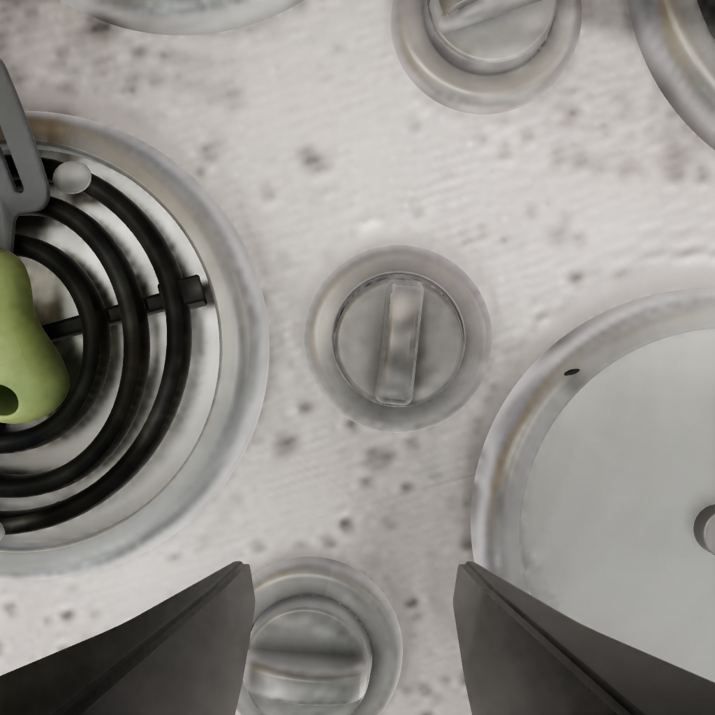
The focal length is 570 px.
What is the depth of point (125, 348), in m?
0.149
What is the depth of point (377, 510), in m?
0.167
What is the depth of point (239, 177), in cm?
16.6
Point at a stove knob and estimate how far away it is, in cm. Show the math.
Location: (385, 325)
Edge pixels: (353, 296), (444, 388)
Size in the image = sqrt((444 - 353)**2 + (388 - 296)**2) = 129 px
Real size ~ 3.5 cm
Depth = focal length * real size / size in the image = 570 * 3.5 / 129 = 15.5 cm
